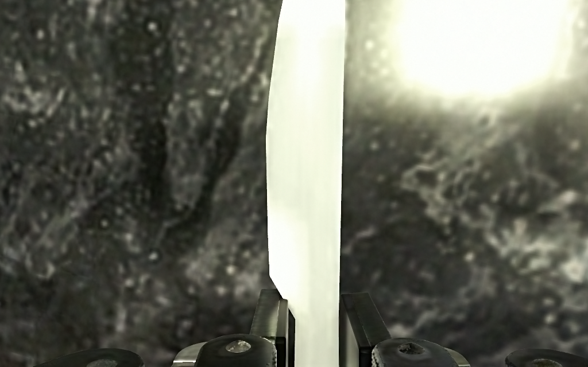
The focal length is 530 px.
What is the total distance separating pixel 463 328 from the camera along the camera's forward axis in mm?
183

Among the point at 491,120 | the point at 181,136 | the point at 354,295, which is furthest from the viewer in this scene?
the point at 181,136

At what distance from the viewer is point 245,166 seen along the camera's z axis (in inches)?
7.66

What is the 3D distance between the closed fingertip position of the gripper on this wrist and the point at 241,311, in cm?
7.9

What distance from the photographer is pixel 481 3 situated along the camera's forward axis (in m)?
0.172

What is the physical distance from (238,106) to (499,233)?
10.1 centimetres

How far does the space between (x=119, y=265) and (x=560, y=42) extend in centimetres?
17.7

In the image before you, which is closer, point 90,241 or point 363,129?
point 363,129

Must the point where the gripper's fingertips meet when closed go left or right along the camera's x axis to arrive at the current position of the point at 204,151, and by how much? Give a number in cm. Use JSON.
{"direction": "left", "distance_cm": 3.8}

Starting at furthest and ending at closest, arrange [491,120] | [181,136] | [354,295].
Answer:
[181,136] → [491,120] → [354,295]

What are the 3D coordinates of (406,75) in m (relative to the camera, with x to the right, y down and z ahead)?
(0.038, -0.037, 0.179)

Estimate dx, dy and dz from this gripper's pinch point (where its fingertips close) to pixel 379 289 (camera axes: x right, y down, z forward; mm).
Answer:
(26, 2, 62)

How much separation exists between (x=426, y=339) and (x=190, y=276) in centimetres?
9.0

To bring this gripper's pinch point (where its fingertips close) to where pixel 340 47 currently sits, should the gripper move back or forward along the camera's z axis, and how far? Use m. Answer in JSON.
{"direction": "back", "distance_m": 0.018}

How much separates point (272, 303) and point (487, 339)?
105mm

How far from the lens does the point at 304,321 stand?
112mm

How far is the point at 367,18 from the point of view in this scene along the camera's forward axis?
18.0cm

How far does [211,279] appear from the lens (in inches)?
7.94

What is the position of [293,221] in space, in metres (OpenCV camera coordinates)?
(0.000, 0.008, 0.111)

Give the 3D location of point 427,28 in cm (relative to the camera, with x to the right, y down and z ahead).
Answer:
(4.4, -5.2, 17.6)

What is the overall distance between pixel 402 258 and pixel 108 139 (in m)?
0.120

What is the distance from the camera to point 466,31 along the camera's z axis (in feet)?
0.569

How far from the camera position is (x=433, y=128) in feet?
0.586

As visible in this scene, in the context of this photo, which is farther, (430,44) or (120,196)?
(120,196)

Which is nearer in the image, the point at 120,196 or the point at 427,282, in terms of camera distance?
the point at 427,282

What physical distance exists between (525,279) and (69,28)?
19.0 cm

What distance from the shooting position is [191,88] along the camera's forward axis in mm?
196
